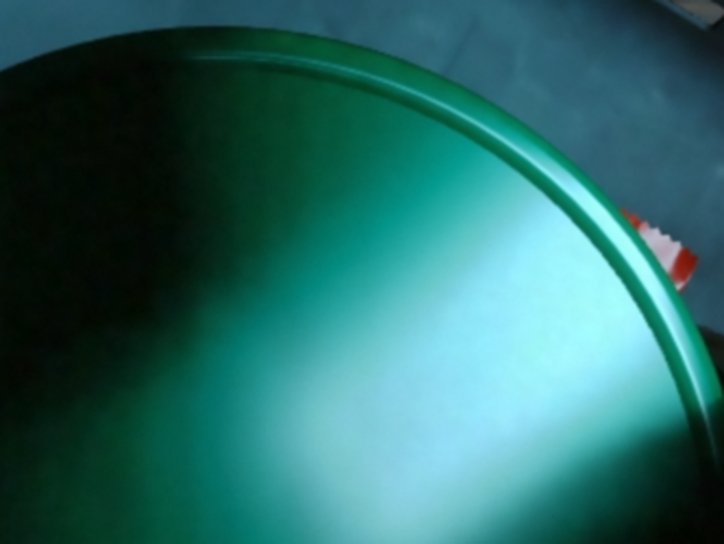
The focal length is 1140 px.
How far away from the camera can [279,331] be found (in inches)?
2.76

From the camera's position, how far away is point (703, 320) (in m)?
0.264

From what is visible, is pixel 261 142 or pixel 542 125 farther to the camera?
pixel 542 125

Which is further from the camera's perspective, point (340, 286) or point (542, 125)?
point (542, 125)

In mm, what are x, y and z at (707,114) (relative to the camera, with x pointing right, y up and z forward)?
(80, 36, 264)

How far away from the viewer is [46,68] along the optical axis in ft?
0.225

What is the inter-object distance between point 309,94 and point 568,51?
206 mm

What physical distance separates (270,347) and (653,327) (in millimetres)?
24

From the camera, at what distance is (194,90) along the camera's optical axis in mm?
69

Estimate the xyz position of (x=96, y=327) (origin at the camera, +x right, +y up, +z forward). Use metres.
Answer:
(-0.016, -0.003, 0.070)

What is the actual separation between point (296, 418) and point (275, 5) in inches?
8.18

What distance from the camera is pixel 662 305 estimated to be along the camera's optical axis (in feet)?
0.229

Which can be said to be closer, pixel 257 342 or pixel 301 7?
pixel 257 342

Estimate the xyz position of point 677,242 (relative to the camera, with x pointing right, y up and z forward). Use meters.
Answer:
(0.071, 0.007, 0.258)

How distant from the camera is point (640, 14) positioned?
25.4 cm

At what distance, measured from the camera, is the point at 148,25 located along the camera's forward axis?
0.265 m

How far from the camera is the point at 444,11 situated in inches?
10.43

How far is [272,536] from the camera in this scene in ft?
0.232
